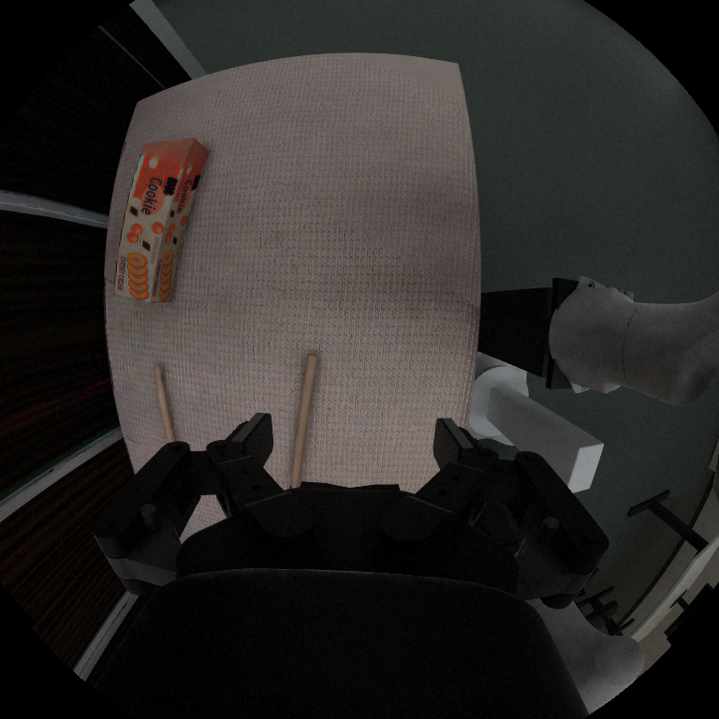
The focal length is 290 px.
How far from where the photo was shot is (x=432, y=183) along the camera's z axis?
345 millimetres

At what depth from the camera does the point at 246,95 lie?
1.025 feet

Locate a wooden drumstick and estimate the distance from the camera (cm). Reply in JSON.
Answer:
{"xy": [309, 373], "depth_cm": 37.6}

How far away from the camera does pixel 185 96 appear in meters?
0.305

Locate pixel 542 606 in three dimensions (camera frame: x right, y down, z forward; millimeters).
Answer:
(323, 435, 309)

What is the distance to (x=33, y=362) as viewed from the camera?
25.5cm

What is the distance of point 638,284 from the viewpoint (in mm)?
992

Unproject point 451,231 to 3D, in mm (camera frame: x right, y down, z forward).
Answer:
(125, -173, 357)

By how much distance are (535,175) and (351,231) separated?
3.756ft

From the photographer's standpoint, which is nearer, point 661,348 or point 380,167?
point 661,348

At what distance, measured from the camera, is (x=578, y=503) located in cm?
6.3

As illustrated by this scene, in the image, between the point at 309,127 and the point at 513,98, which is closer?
the point at 309,127

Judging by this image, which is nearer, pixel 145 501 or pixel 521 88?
pixel 145 501

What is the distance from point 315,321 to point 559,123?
1.603 metres

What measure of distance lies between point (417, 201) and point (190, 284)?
34.2 cm

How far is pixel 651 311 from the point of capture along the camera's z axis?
20.3 cm

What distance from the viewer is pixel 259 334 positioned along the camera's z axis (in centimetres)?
38.3

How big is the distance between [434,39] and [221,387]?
5.830ft
